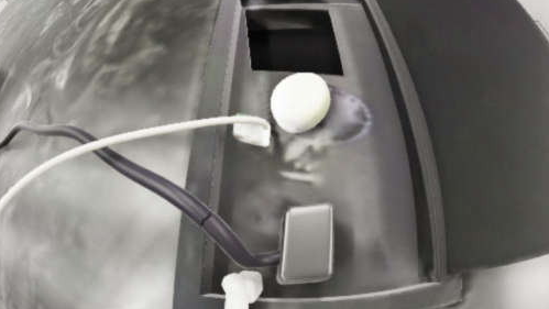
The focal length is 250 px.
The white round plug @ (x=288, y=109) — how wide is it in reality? 3.1 centimeters.
